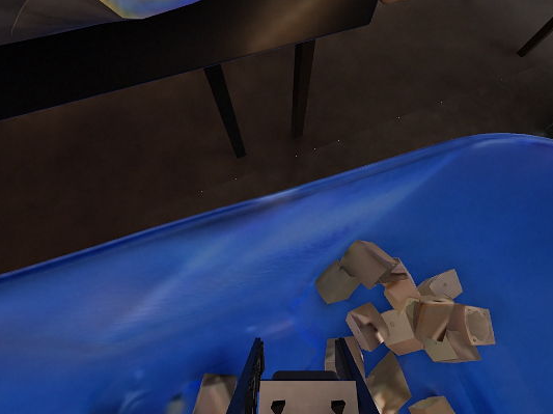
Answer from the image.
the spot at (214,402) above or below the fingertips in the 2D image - below
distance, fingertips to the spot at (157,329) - 15.8 centimeters
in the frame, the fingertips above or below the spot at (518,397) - above
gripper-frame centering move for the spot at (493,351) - 22.5 centimeters right, 5.9 centimeters down
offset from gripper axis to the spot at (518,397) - 23.9 centimeters right, 10.1 centimeters down
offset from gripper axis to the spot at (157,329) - 14.4 centimeters left, 1.9 centimeters down
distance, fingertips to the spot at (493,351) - 25.0 centimeters
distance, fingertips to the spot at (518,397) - 27.1 centimeters
